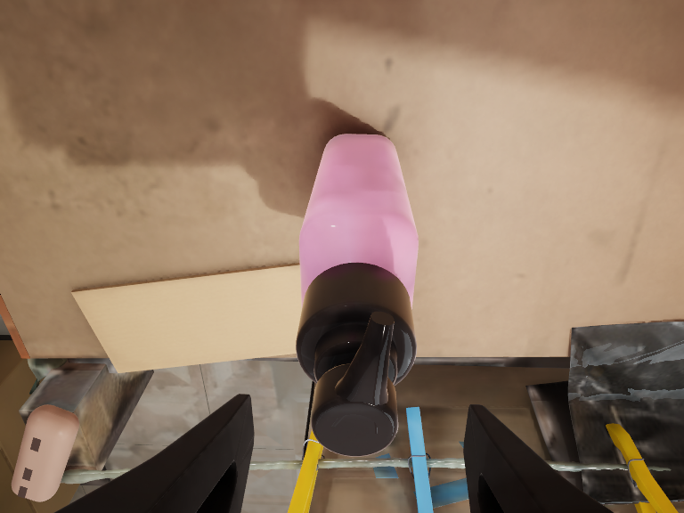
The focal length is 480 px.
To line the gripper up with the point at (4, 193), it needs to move 0.201 m to the left.
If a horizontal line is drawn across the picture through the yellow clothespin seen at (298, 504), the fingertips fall above it.
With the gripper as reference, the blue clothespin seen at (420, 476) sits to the right.
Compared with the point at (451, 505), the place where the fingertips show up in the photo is higher.
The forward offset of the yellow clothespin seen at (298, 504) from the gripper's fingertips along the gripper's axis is 0.118 m.
